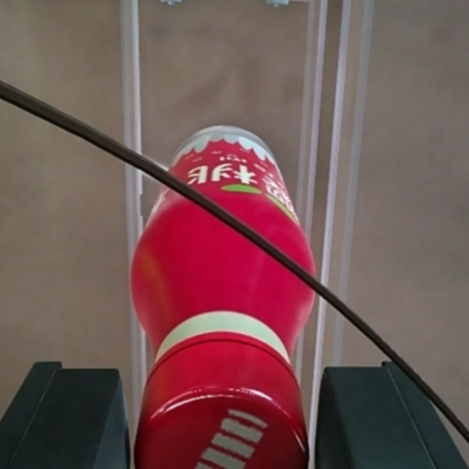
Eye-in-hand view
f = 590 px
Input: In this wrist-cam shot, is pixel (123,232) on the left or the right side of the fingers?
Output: Left, no doubt.
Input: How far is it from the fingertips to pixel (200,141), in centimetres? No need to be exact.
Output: I estimate 14 cm.
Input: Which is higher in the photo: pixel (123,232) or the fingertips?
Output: In the photo, pixel (123,232) appears higher than the fingertips.
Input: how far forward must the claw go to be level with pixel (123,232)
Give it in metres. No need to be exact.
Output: 0.18 m forward.
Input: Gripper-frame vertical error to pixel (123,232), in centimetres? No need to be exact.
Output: Move the gripper 3 cm down.
